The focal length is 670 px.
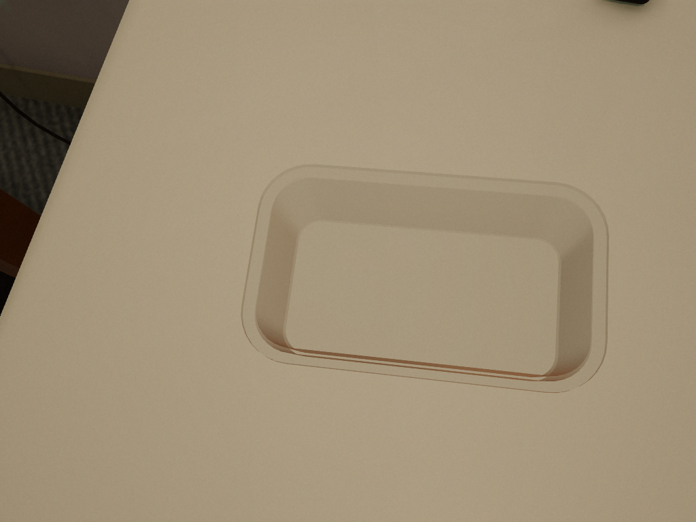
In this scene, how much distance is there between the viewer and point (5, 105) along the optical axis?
1.14 meters

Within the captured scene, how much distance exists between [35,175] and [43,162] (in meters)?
0.02

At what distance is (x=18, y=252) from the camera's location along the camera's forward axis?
517 millimetres

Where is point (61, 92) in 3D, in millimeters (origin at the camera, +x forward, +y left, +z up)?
(1085, 466, 273)

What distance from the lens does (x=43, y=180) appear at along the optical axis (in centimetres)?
109.4

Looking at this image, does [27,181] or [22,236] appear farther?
[27,181]

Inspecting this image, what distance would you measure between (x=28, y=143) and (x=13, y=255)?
69.3 cm

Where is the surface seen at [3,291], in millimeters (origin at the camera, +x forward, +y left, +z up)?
(1021, 526, -47)

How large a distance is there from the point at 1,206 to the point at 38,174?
2.198 ft

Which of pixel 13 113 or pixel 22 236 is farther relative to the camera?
pixel 13 113

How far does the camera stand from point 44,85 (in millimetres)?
1072

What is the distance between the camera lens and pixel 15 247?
1.679 ft

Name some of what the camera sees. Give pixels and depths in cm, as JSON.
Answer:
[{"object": "rectangular tub", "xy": [348, 256], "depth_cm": 20.8}]

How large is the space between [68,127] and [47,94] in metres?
0.06

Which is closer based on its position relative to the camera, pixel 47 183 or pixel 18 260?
pixel 18 260

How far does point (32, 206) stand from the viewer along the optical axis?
1.08m

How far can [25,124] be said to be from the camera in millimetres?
1127

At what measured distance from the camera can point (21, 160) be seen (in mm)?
1108
